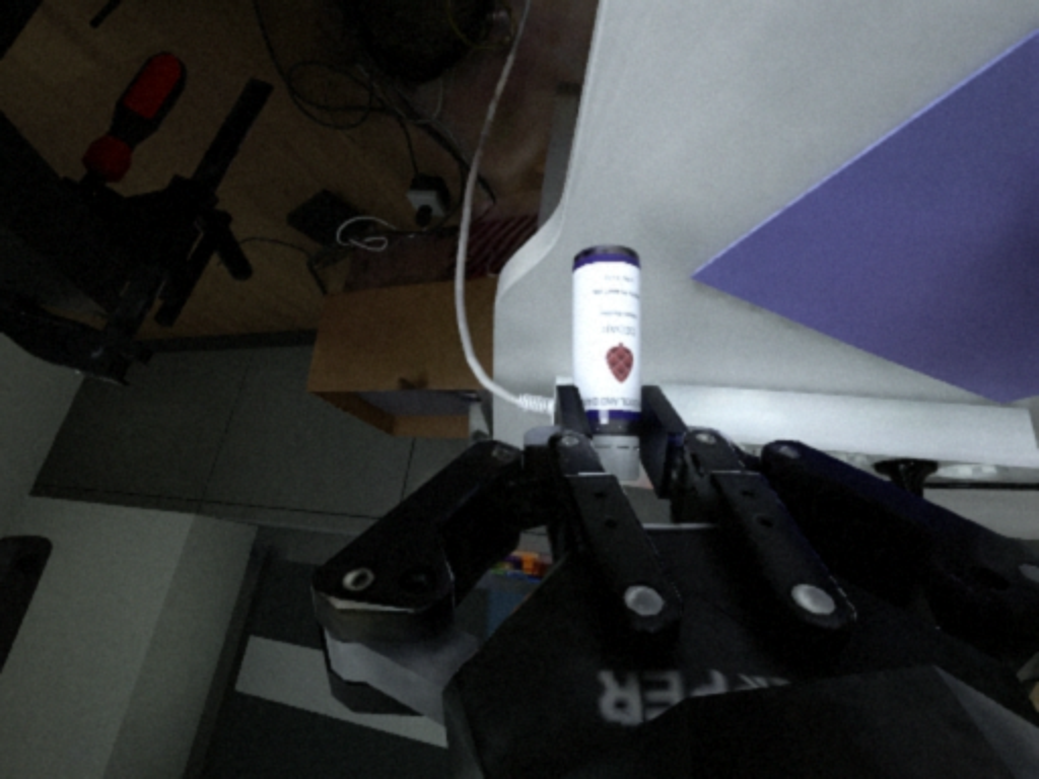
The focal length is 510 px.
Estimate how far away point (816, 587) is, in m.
0.078
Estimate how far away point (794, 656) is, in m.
0.074
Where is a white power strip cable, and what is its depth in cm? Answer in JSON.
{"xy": [467, 345], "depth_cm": 42.2}
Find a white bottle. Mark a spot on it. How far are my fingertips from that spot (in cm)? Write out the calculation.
Where the fingertips would meet: pixel (604, 411), depth ≈ 17.6 cm
White bottle: pixel (619, 285), depth ≈ 16.6 cm
Ahead = object depth − fingertip depth = 16.6 − 17.6 = -1.0 cm
Right of the fingertips ≈ 0.4 cm
Down from the fingertips ≈ -4.2 cm
Straight-line distance = √(ahead² + right² + down²) = √((-1.0)² + 0.4² + (-4.2)²) = 4.3 cm
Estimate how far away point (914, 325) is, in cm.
26.2
